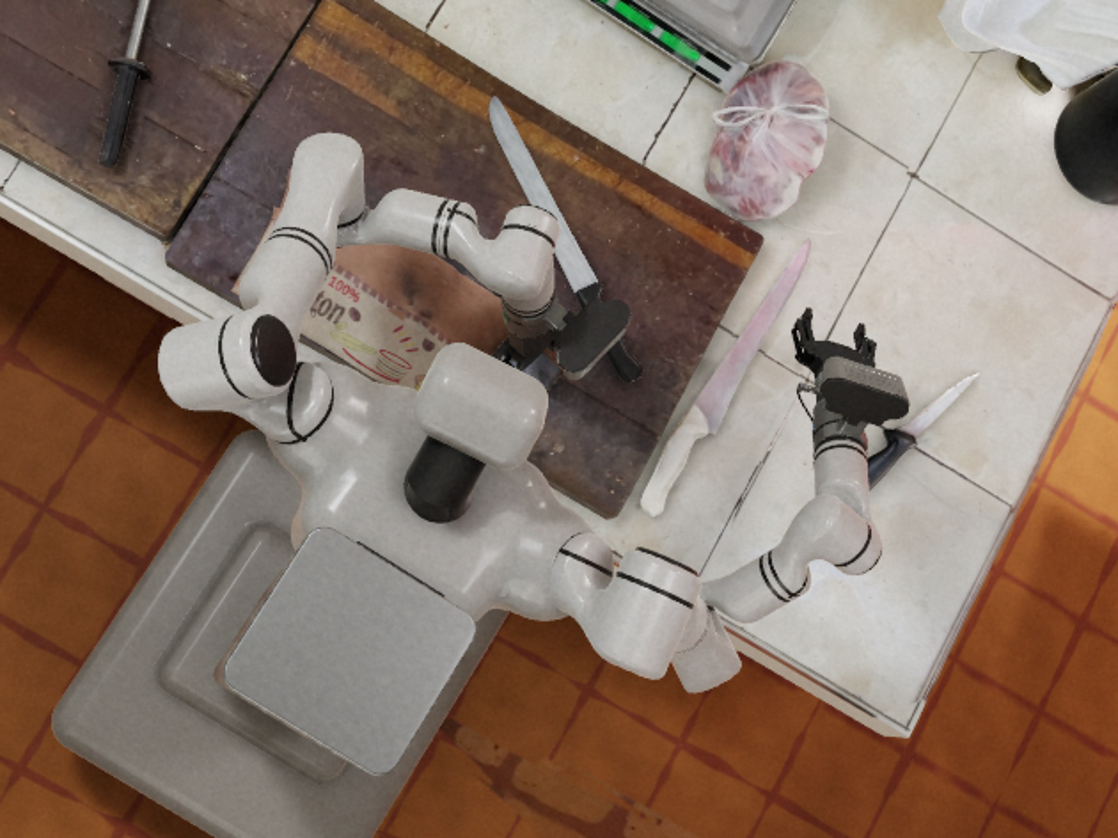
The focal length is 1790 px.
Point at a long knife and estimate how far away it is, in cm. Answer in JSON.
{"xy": [732, 371], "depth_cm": 224.1}
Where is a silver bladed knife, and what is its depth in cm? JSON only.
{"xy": [582, 288], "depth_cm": 217.3}
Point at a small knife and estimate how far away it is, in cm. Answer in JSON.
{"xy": [913, 428], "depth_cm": 227.9}
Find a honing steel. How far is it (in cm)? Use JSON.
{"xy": [118, 123], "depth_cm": 205.6}
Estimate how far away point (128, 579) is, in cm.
293.1
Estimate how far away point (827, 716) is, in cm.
315.2
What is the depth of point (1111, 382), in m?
3.358
